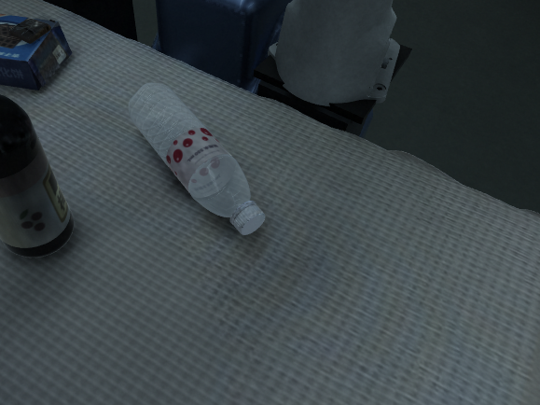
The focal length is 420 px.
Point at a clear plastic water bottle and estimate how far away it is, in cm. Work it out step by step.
Position in the image: (172, 122)
Edge pixels: (168, 167), (209, 130)
Apparent span = √((209 − 168)² + (167 − 130)²) = 55 px
True span ≈ 6.0 cm
Depth = focal length × true span / apparent span = 420 × 6.0 / 55 = 45.8 cm
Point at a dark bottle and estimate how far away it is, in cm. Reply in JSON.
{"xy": [4, 164], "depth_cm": 31.1}
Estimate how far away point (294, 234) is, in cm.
45.5
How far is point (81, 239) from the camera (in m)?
0.43
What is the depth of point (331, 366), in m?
0.38
